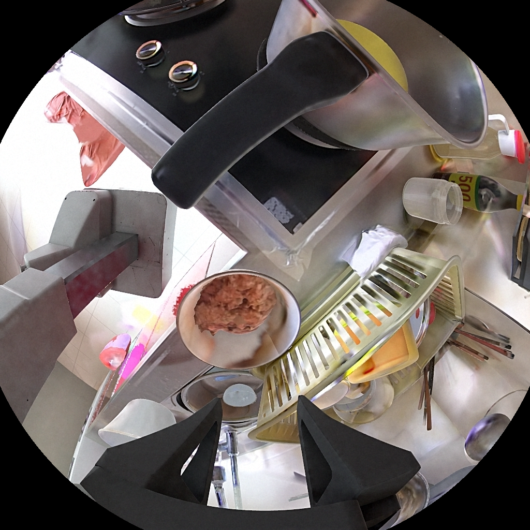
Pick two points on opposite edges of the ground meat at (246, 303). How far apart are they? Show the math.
Real size ~ 14.1 cm
Endpoints: (195, 306), (276, 302)
Size in pixels = sqrt((276 - 195)**2 + (306 - 302)**2) = 81 px
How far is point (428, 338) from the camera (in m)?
0.305
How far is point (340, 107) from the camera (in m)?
0.130
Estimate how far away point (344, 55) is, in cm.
6.4
